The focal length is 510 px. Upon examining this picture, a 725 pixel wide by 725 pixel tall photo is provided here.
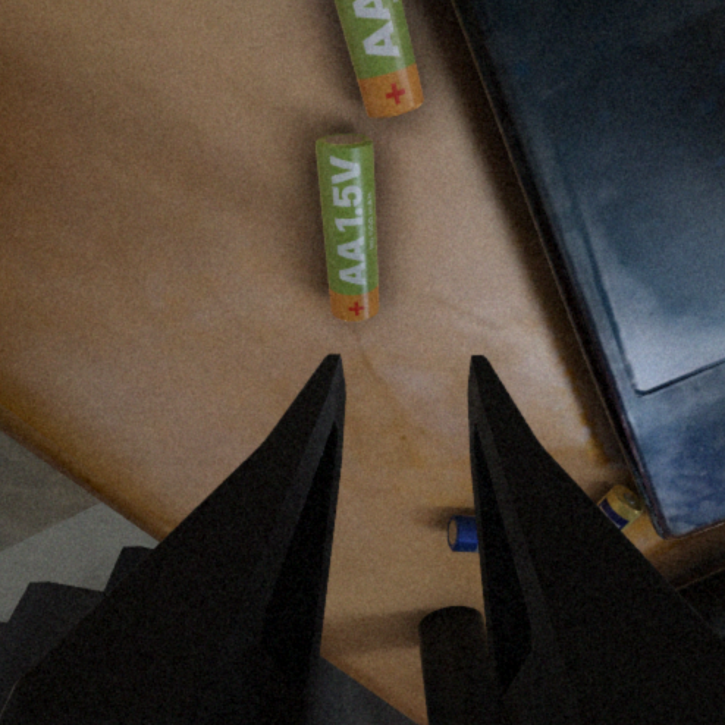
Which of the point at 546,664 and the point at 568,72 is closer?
the point at 546,664

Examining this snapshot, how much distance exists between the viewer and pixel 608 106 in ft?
0.363

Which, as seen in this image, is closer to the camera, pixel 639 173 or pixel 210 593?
pixel 210 593

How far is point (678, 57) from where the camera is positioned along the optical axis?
0.104 meters

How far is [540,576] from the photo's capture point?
6.2 cm

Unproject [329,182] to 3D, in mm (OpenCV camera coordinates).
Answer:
(-7, -46, 124)

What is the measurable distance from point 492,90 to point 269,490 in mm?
98

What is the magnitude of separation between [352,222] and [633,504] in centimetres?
17.0

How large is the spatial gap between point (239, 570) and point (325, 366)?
5.1 cm

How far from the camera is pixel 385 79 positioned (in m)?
0.108

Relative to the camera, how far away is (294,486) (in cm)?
8.2

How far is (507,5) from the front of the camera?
9.8 cm

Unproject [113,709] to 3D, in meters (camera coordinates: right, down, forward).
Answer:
(-0.023, 0.032, 0.054)

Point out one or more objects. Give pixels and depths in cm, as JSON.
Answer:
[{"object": "green battery", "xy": [342, 153], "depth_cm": 11.8}]

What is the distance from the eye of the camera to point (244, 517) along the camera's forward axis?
7.4 centimetres

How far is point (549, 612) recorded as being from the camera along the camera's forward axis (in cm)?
5.8

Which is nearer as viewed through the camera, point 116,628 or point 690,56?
point 116,628
